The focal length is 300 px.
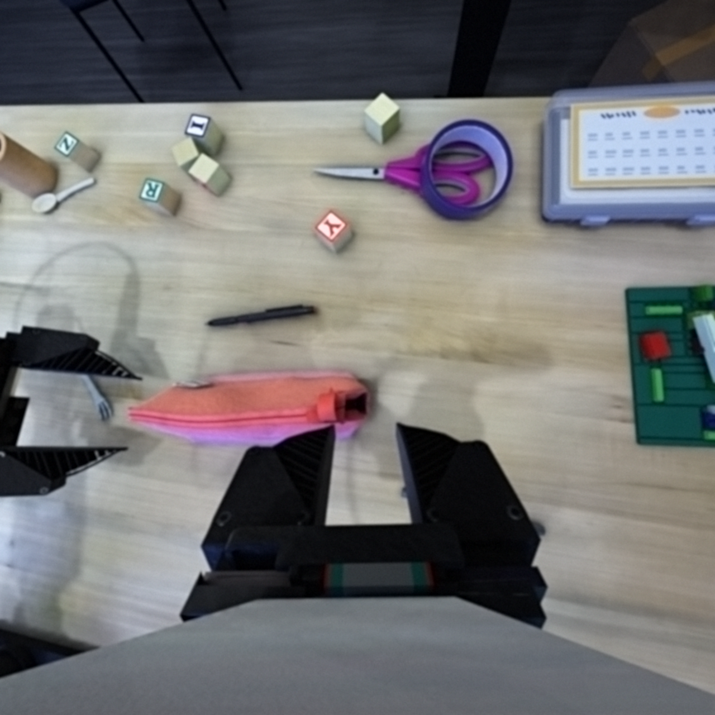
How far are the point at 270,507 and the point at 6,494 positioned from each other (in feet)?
1.013

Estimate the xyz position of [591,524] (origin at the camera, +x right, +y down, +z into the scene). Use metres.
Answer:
(0.230, 0.164, 0.292)

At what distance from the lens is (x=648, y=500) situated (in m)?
0.288

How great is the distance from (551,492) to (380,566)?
0.979 ft

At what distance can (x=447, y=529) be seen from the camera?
92 millimetres

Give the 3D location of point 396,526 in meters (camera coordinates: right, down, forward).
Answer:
(0.012, 0.053, 0.093)

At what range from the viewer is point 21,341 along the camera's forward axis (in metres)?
0.276

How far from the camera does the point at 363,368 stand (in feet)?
1.104

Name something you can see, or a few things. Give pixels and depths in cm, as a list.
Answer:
- toy block (159, 190): 36.2 cm
- zippered bag (344, 401): 26.0 cm
- tape roll (475, 135): 31.9 cm
- black pen (215, 322): 35.5 cm
- brown cup (18, 168): 37.9 cm

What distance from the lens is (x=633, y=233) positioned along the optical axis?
12.36 inches

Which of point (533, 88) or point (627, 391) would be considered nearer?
point (627, 391)

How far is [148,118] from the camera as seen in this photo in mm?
410

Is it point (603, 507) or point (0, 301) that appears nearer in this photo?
point (603, 507)

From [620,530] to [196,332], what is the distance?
50.4 centimetres

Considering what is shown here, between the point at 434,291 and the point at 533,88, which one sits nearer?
the point at 434,291

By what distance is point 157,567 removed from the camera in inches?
13.57

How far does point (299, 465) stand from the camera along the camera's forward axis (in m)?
0.143

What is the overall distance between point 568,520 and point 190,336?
0.465 m
